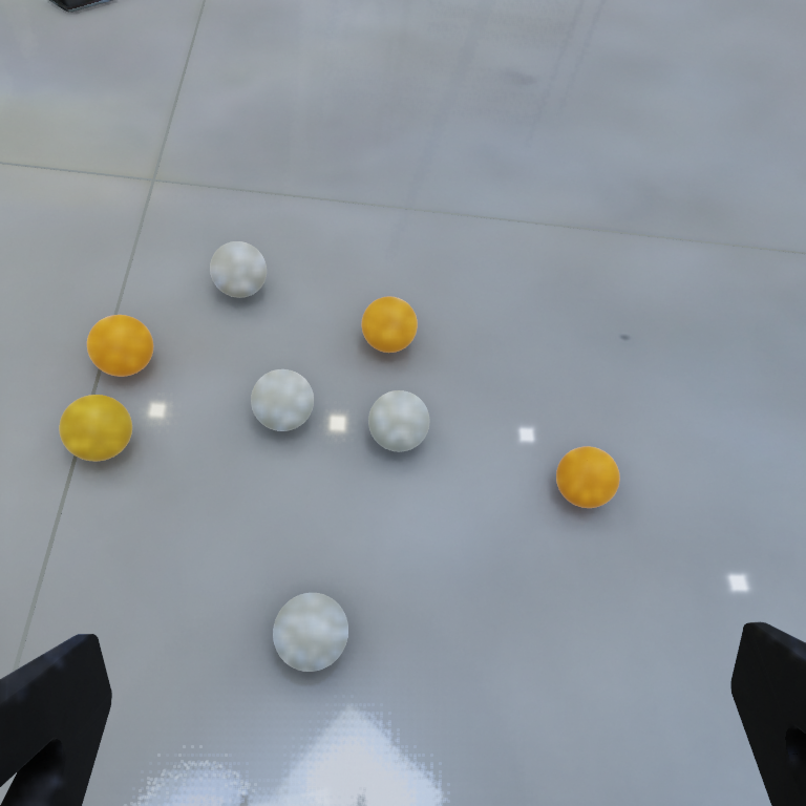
[request] The gripper must shift which way to line up with the white ball at pixel 276,401, left or right?
[reply] left
[request] If you want to line up with the orange ball at pixel 127,350, is it a left or a right move?
[reply] left
[request] Distance from the jaw tips to the white ball at pixel 276,401 along the approach axis?
[reply] around 11.9 inches
[request] How far is the spot at pixel 66,435 displaced sideways from the gripper fingers?
[reply] left: 7.8 inches
